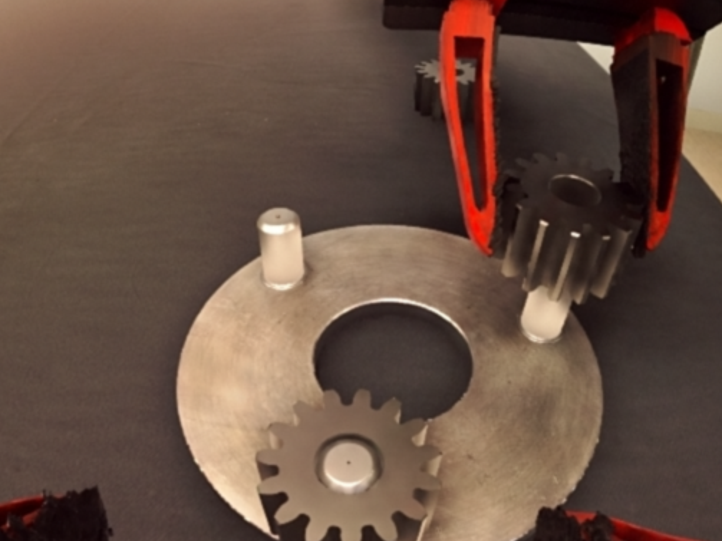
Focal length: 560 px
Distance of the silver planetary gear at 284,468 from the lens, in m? 0.116
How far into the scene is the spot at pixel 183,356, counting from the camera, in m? 0.172
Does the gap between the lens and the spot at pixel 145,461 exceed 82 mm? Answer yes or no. yes
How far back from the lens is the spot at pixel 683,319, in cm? 19.9
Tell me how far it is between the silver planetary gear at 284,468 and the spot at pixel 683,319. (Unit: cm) 17.1
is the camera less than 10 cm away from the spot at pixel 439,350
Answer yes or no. no
